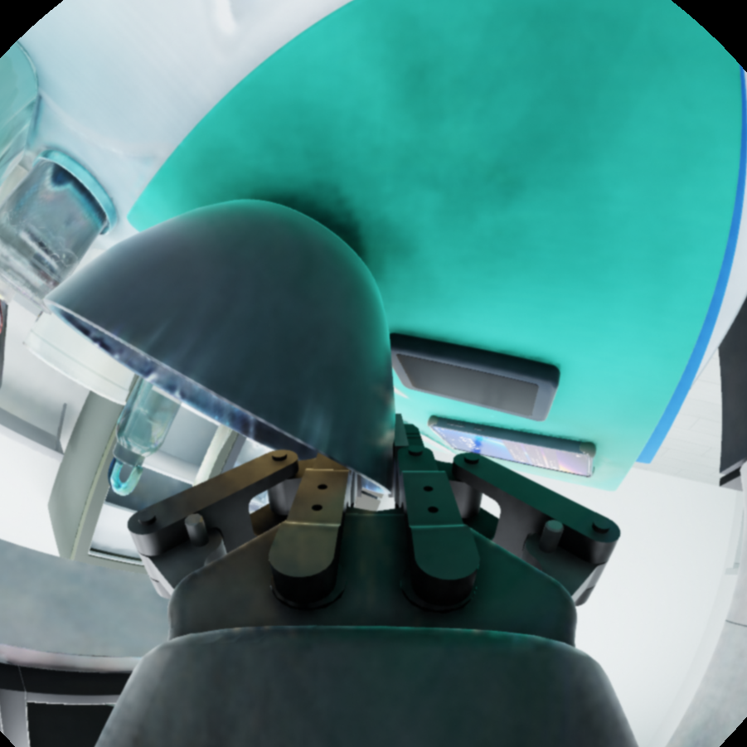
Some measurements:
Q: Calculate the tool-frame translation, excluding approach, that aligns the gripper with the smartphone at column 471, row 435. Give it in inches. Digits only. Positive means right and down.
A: 3.6, 2.6
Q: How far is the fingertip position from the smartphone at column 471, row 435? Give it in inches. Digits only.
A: 7.5
